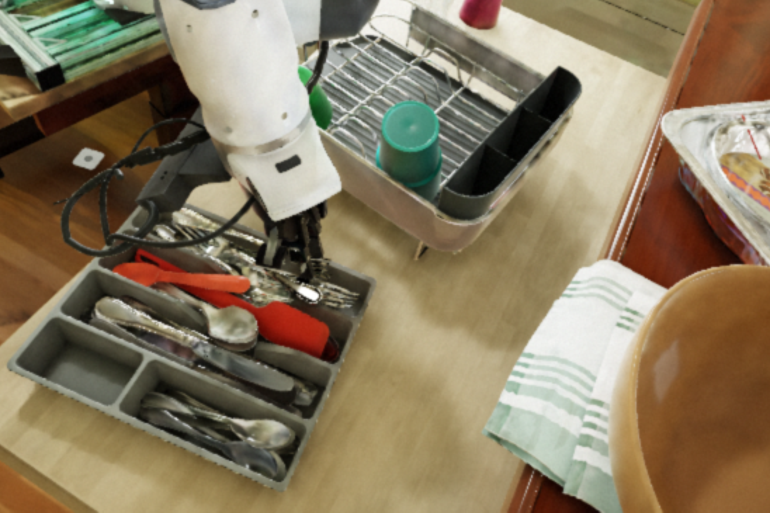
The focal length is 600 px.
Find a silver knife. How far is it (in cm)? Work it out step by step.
Position in the image: (132, 318)
Opposite edges: (97, 303), (292, 387)
Apparent span = √((292 − 97)² + (387 − 303)²) = 212 px
Actual span ≈ 23.8 cm
Depth = focal length × actual span / apparent span = 600 × 23.8 / 212 = 67.4 cm
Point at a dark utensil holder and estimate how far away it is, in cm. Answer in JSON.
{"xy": [484, 183], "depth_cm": 77.7}
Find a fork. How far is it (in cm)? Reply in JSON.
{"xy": [196, 218], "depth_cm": 70.2}
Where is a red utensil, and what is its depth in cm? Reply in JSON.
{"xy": [308, 332], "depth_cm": 66.5}
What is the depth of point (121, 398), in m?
0.59
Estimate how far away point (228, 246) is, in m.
0.72
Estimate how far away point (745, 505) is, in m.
0.49
